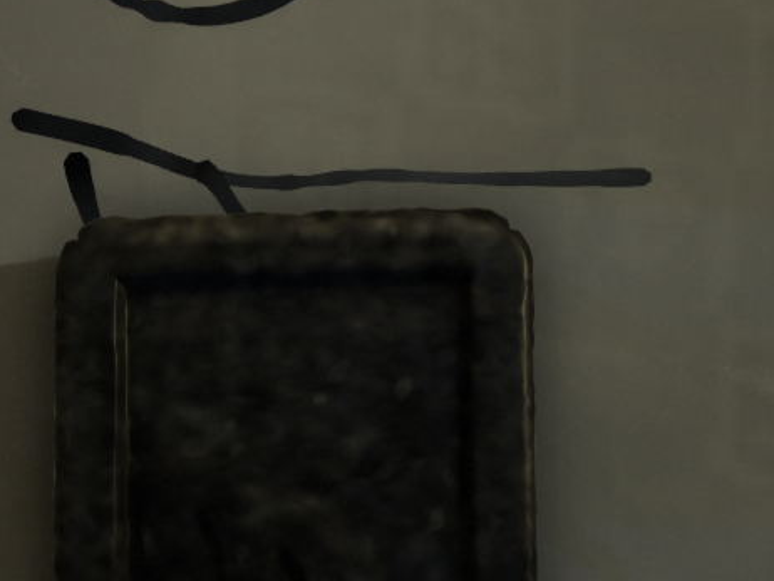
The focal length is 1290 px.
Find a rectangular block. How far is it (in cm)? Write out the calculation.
Pixel: (387, 406)
Edges: (54, 534), (537, 534)
Apparent span = 537 - 54 = 483 px
True span: about 5.0 cm
Distance = focal length * true span / apparent span = 1290 * 5.0 / 483 = 13.4 cm
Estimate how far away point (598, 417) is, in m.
0.162
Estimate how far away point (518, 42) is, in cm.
16.2
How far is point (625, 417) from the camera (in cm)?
16.2
